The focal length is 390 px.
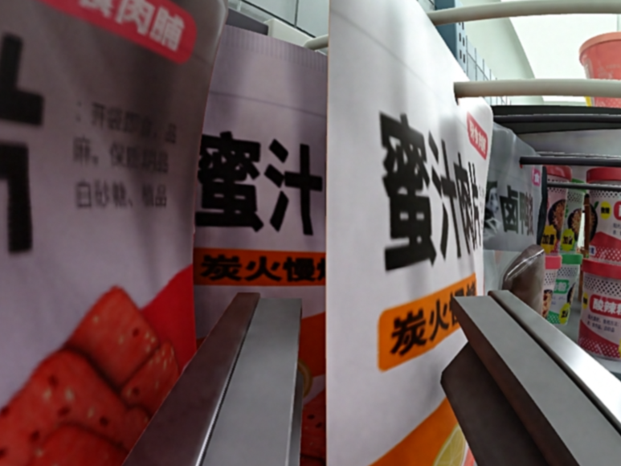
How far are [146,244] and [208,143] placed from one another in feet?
0.16

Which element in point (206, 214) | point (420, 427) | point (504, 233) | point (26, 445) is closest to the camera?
point (26, 445)

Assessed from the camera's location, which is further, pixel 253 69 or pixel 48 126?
pixel 253 69

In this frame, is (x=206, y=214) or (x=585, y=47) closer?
(x=206, y=214)

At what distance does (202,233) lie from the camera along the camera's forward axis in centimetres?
10.8

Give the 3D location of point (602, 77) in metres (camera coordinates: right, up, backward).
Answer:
(0.353, 0.198, -0.359)

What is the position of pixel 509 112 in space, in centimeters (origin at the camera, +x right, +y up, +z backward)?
(22.9, 14.3, -39.8)

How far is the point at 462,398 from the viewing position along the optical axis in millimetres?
61

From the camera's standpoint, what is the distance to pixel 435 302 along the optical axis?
7.5cm

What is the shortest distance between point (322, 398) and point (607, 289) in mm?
405

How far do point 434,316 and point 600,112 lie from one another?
414 mm

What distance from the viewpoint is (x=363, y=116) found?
0.06 m

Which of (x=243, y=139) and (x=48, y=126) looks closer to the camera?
(x=48, y=126)

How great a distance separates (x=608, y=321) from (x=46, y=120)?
1.642ft

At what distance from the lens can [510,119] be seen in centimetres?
21.8

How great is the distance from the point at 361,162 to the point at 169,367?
0.05 metres

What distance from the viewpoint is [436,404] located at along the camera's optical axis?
7.3 centimetres

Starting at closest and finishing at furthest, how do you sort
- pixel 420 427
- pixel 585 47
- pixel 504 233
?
pixel 420 427 → pixel 504 233 → pixel 585 47

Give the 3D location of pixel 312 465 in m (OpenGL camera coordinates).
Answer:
(0.000, -0.083, -0.123)

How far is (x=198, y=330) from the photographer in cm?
11.1

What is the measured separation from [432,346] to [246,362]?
41mm

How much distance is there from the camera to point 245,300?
65 mm

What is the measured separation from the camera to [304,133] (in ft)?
0.40
